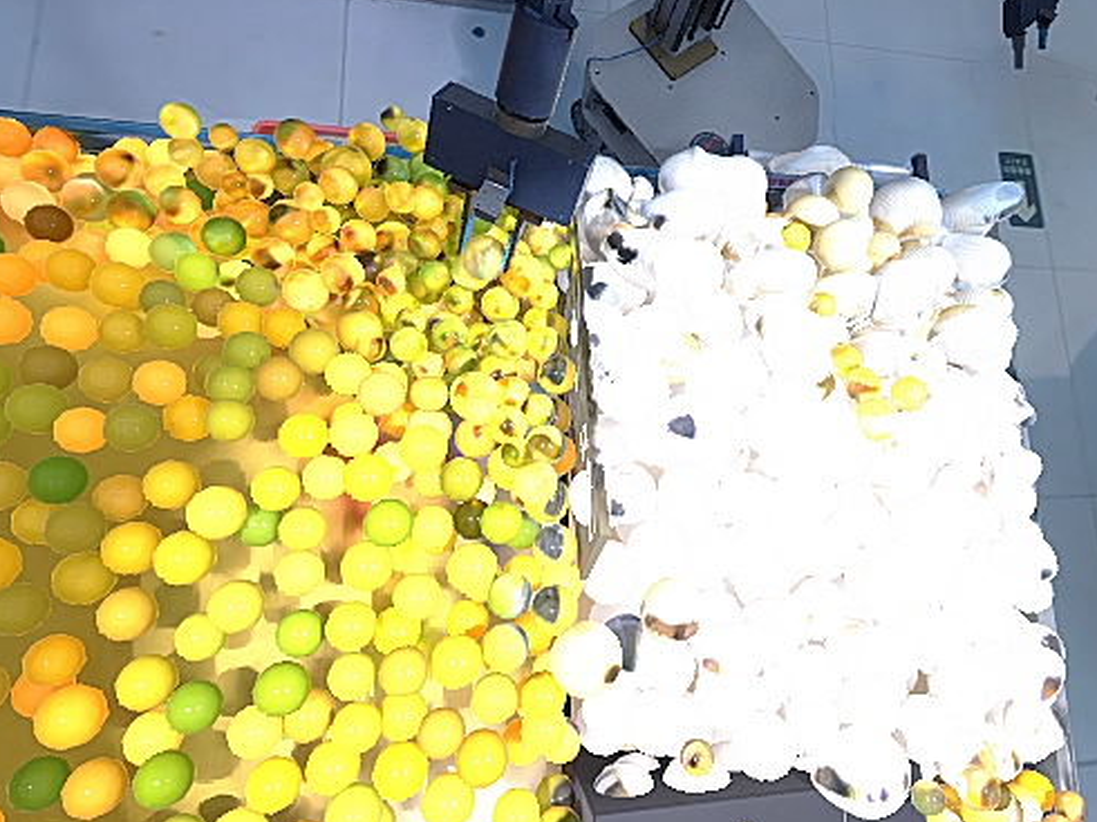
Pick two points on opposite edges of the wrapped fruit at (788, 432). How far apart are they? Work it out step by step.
Real span ≈ 8.8 cm
Edges: (788, 389), (788, 460)
Span in pixels = 460 − 389 = 71 px
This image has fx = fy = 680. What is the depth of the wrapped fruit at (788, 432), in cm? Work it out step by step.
Depth = focal length × real span ÷ span in pixels = 680 × 8.8 ÷ 71 = 84.3 cm
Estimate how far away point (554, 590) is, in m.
0.783
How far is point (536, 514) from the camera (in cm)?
81.3
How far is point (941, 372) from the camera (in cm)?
105.3
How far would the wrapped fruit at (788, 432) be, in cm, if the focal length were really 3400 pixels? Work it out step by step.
Depth = focal length × real span ÷ span in pixels = 3400 × 8.8 ÷ 71 = 421.4 cm
